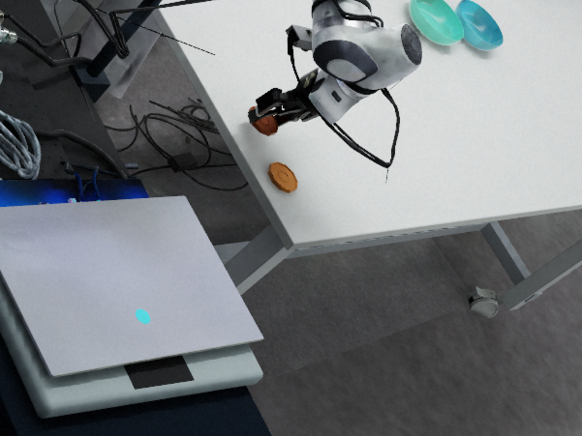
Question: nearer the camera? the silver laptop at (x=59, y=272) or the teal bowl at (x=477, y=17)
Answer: the silver laptop

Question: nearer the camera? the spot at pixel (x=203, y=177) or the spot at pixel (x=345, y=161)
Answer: the spot at pixel (x=345, y=161)

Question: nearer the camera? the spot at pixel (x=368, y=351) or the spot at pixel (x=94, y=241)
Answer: the spot at pixel (x=94, y=241)

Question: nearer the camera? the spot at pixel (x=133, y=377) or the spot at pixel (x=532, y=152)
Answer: the spot at pixel (x=133, y=377)

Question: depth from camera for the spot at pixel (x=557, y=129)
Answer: 11.4 feet

